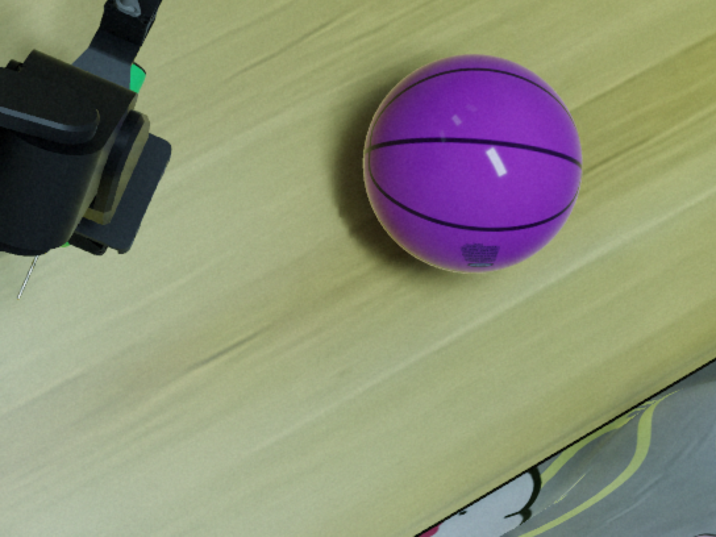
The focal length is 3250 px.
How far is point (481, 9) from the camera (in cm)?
203.2
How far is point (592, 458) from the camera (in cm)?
203.1
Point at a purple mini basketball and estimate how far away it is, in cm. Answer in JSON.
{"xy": [502, 195], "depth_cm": 188.6}
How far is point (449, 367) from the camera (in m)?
2.00
